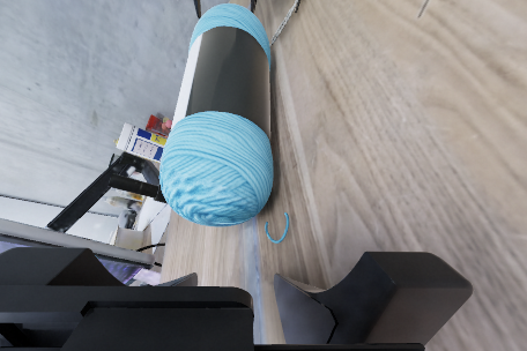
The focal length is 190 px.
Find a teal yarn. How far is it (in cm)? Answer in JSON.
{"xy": [223, 171], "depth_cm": 13.7}
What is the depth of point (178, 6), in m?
0.571
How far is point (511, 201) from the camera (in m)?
0.080
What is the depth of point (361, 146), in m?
0.137
